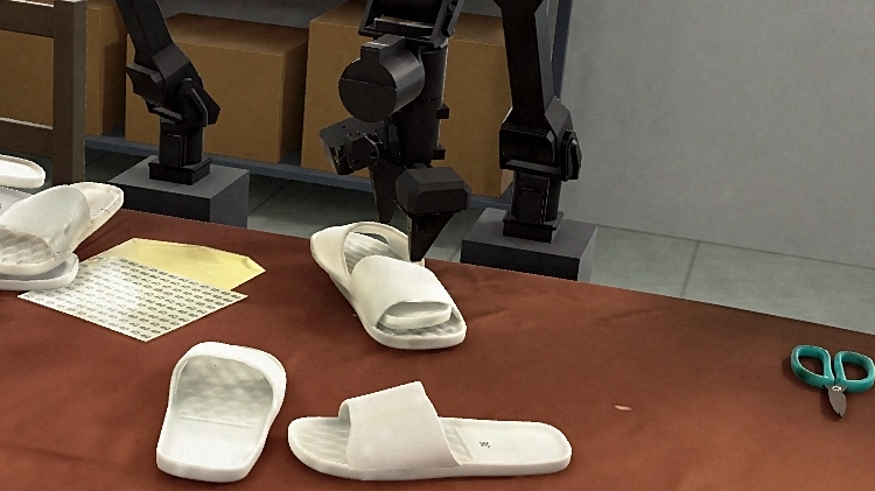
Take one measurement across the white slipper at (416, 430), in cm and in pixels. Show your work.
Real size ≈ 22.8 cm
Edges: (288, 436), (548, 425)
Apparent size = √((548 − 288)² + (436 − 425)²) = 260 px
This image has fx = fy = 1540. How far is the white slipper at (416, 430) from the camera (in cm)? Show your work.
Distance = focal length × real size ÷ apparent size = 1540 × 22.8 ÷ 260 = 135.0 cm
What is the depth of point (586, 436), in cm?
133.8
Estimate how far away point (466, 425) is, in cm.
131.9
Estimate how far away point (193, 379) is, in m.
1.37
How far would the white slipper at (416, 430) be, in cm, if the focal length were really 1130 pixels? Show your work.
Distance = focal length × real size ÷ apparent size = 1130 × 22.8 ÷ 260 = 99.1 cm
